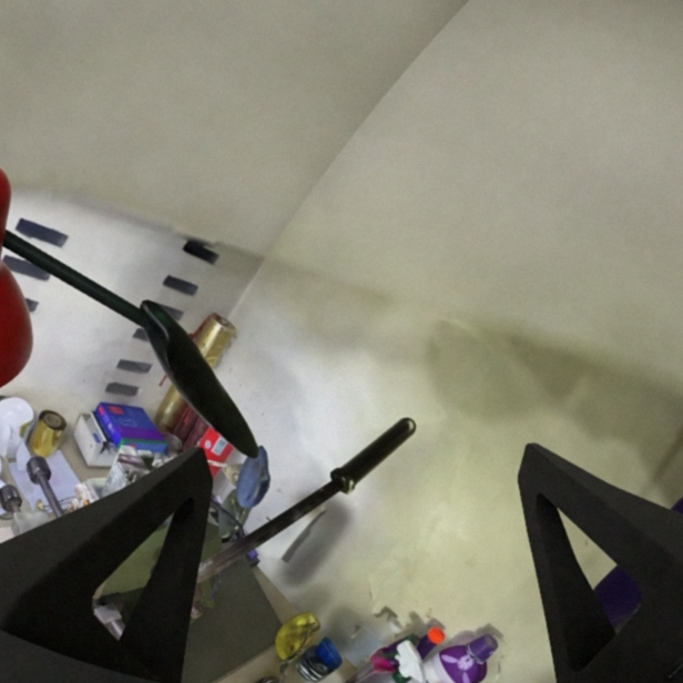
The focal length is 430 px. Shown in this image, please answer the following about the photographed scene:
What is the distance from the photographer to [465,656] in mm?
567

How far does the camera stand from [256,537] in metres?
0.401

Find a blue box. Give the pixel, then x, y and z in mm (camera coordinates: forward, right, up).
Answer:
(119, 422), at (832, -482, -170)

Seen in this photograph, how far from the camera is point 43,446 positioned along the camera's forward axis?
2.282ft

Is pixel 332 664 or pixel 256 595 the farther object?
pixel 256 595

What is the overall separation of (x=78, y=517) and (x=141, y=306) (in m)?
0.236

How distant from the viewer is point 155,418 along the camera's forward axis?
979 millimetres

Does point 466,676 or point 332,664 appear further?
point 332,664

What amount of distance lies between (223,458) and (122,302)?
0.636m

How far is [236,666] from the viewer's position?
53.9 centimetres

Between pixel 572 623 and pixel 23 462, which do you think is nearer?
pixel 572 623

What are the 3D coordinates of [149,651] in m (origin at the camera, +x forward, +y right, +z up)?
(0.076, -0.048, -0.072)

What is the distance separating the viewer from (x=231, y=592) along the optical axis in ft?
2.270

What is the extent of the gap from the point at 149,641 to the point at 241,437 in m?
0.295

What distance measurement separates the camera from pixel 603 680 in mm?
55

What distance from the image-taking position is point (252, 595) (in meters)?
0.715

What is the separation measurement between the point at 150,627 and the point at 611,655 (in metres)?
0.102

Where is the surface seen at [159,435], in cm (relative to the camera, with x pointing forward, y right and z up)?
(90.2, -41.7, -20.8)
